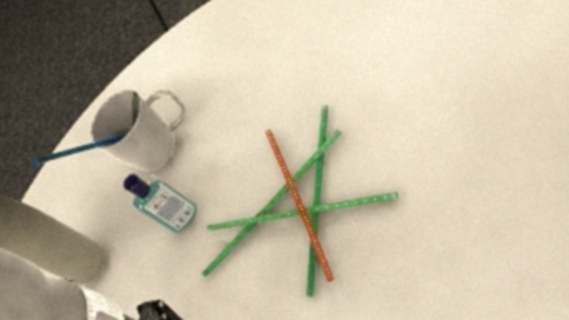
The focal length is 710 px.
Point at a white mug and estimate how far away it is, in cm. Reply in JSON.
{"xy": [157, 144], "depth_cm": 100.0}
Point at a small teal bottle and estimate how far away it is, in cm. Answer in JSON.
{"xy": [162, 197], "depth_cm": 91.5}
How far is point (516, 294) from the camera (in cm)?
69.0
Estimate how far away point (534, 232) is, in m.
0.704
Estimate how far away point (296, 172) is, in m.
0.882
